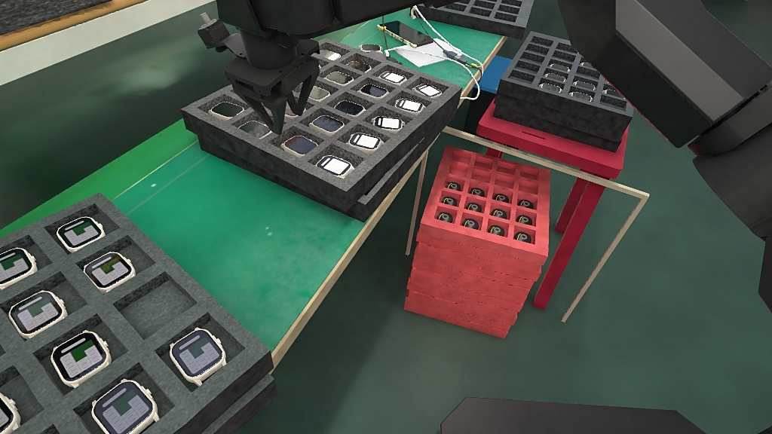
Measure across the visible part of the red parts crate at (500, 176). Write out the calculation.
Actual span: about 32.9 cm
Opposite edges: (432, 187), (548, 218)
Span in pixels = sqrt((548 - 432)^2 + (218 - 187)^2) = 120 px
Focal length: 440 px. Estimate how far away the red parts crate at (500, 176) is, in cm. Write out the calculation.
Depth = focal length * actual span / span in pixels = 440 * 32.9 / 120 = 120.6 cm
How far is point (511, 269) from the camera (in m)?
1.173
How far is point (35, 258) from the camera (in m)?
0.472
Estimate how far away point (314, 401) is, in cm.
119.4
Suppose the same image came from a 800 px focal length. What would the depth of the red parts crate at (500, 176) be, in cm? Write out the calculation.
Depth = focal length * actual span / span in pixels = 800 * 32.9 / 120 = 219.3 cm
